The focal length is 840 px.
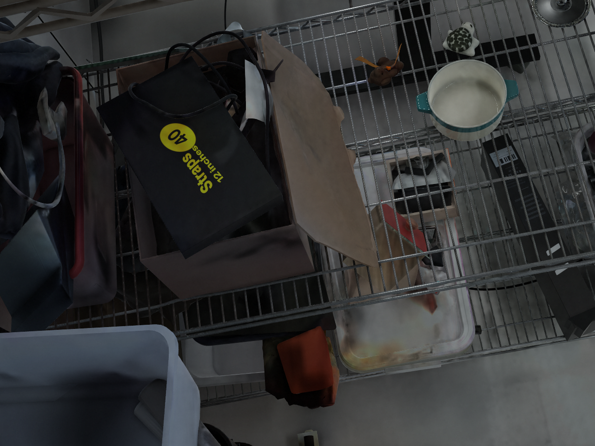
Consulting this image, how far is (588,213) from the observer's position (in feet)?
5.835

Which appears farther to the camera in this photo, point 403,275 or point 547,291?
point 547,291

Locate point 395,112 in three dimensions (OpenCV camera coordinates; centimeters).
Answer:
(25.9, -29.3, 222.2)

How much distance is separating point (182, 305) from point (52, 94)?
0.545 meters

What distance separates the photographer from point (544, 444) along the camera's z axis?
6.136 ft

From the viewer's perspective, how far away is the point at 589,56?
2190mm

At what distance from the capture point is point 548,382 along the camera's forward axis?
1917 millimetres

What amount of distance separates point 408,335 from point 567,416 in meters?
0.465

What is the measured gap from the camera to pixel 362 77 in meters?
2.190

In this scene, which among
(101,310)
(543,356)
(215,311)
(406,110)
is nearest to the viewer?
(101,310)

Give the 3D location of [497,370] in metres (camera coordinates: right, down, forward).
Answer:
(0.463, 0.343, 1.943)

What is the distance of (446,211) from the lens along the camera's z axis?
1.345 m

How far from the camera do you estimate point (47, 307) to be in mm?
1166

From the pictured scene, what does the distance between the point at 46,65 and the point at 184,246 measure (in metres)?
0.407

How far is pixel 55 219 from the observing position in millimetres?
1163

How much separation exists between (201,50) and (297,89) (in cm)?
16.7

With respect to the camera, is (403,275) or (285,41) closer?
(403,275)
